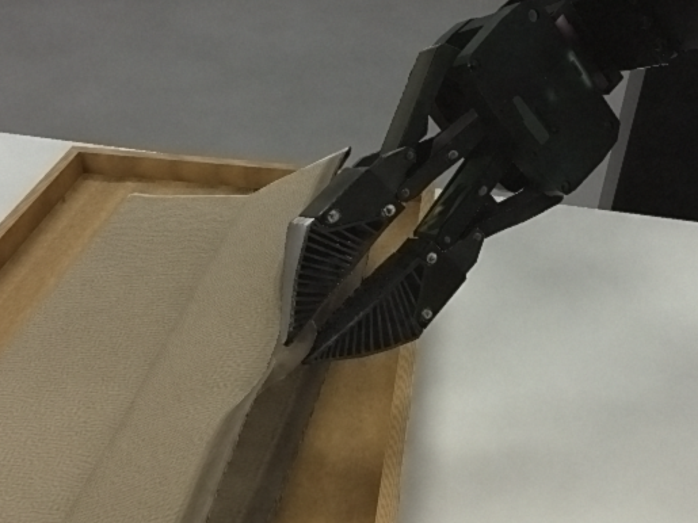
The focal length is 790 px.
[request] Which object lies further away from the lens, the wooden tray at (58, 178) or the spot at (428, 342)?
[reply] The wooden tray at (58, 178)
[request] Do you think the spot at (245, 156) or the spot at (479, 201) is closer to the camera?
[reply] The spot at (479, 201)
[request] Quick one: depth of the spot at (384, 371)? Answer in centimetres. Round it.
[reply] Roughly 41 cm
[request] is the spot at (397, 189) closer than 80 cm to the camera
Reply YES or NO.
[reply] YES
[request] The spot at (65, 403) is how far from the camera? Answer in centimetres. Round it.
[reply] Roughly 38 cm
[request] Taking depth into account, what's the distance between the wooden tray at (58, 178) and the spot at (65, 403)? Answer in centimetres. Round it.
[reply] Roughly 22 cm
